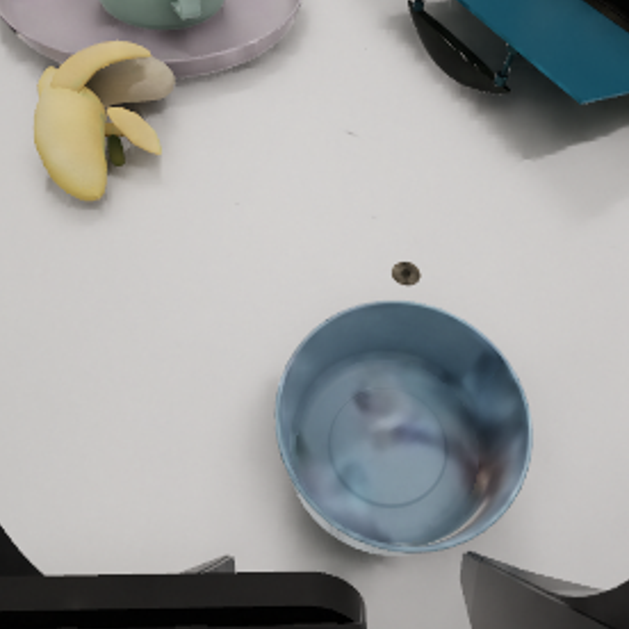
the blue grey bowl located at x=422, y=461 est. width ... 12 cm
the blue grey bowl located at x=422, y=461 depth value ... 25 cm
